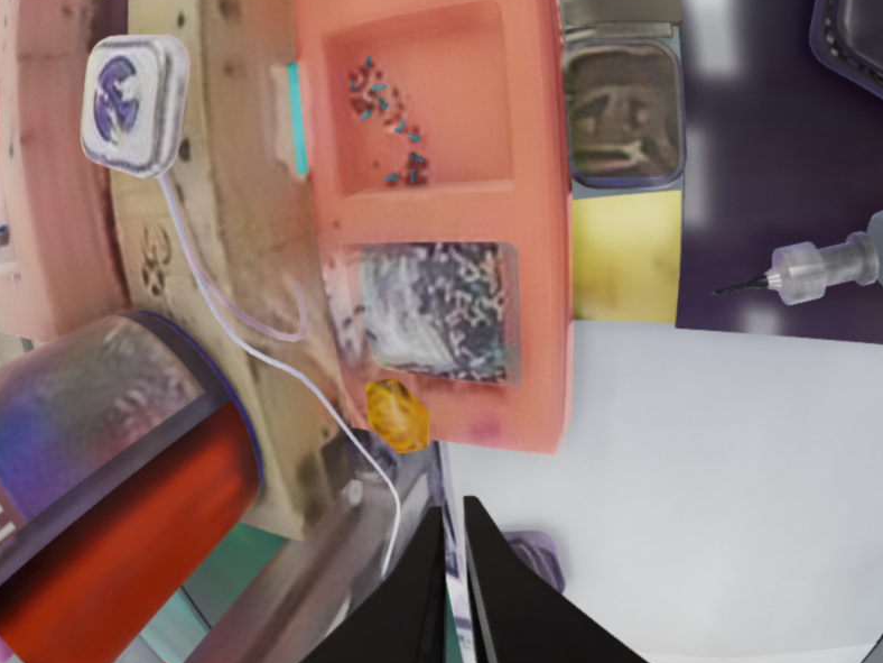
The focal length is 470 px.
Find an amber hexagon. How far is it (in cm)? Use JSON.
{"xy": [396, 401], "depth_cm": 16.9}
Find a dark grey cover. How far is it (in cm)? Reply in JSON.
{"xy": [870, 5], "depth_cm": 7.5}
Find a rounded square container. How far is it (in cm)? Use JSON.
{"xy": [604, 132], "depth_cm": 13.7}
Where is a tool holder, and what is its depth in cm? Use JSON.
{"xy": [135, 435], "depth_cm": 10.7}
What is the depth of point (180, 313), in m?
0.14
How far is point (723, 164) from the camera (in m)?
0.13
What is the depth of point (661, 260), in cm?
14.8
